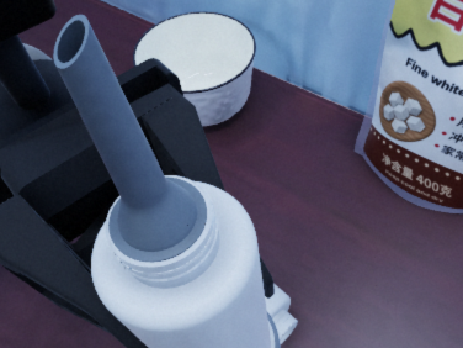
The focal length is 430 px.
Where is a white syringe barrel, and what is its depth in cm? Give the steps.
Location: (217, 296)
Endpoints: (139, 339), (253, 227)
Apparent size = √((253 - 139)² + (339 - 227)²) = 160 px
Physical size ≈ 4.1 cm
Distance = focal length × physical size / apparent size = 430 × 4.1 / 160 = 11.0 cm
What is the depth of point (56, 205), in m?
0.16
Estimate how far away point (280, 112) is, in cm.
45.1
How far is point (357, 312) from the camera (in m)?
0.34
